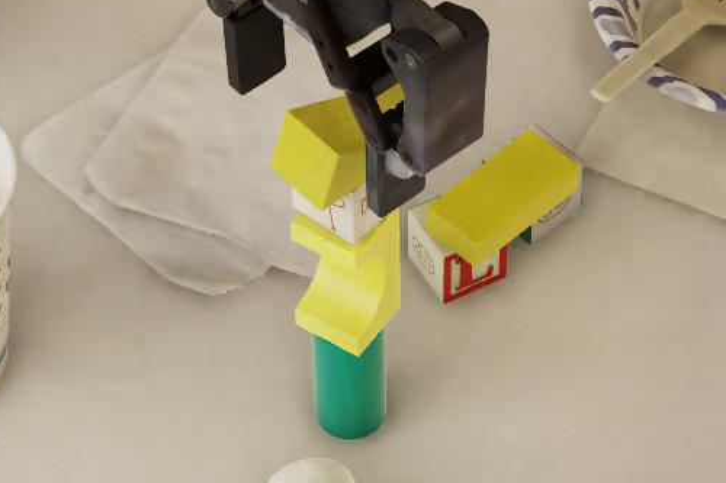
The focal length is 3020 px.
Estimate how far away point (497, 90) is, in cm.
131.1
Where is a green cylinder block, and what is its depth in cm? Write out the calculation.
Location: (352, 415)
Endpoints: (313, 385), (386, 382)
Apparent size = √((386 - 313)² + (385 - 382)²) = 73 px
Actual size ≈ 2.8 cm
Depth = focal length × actual size / apparent size = 3020 × 2.8 / 73 = 115.8 cm
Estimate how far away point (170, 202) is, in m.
1.270
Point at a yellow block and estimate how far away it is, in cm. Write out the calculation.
Location: (336, 302)
Endpoints: (310, 285), (400, 281)
Apparent size = √((400 - 310)² + (285 - 281)²) = 90 px
Actual size ≈ 3.4 cm
Depth = focal length × actual size / apparent size = 3020 × 3.4 / 90 = 114.1 cm
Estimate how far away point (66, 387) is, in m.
1.217
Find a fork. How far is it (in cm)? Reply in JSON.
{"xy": [662, 41], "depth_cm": 127.6}
